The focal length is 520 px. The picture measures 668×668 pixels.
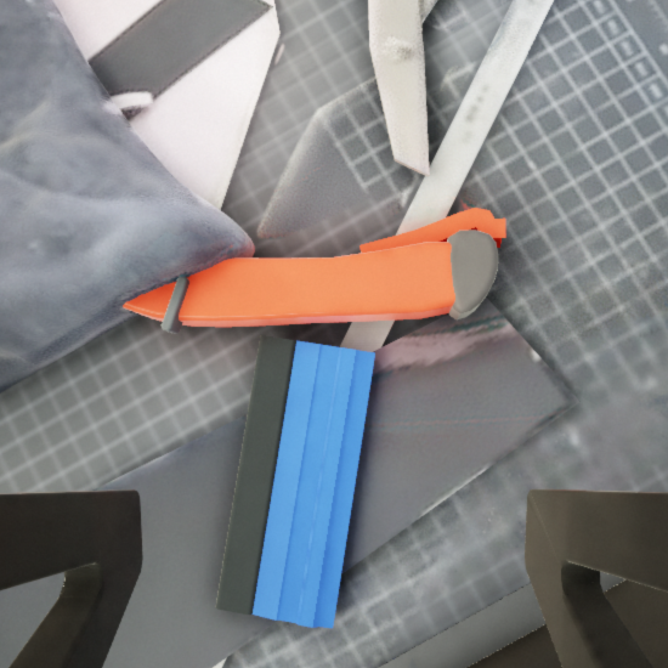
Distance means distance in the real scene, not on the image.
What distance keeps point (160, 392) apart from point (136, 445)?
22 mm

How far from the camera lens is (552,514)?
0.078m

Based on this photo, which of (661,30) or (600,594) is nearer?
(600,594)

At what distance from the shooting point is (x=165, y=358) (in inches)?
7.96

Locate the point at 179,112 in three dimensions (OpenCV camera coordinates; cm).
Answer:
(-6.1, -8.8, 20.8)

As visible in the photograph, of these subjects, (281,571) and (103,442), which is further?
(103,442)

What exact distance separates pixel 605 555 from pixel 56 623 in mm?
73

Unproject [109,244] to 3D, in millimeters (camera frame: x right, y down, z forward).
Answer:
(-72, -29, 168)

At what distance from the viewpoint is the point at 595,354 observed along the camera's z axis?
0.188 m

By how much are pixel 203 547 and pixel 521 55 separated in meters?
0.219

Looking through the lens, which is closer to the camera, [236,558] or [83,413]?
[236,558]

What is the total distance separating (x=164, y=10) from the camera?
21.2cm

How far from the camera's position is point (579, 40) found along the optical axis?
0.200m

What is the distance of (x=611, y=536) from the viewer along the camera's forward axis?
0.062m

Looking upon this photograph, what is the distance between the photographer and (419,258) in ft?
0.579

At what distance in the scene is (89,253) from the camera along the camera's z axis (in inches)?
6.69

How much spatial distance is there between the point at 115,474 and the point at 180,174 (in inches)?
4.69
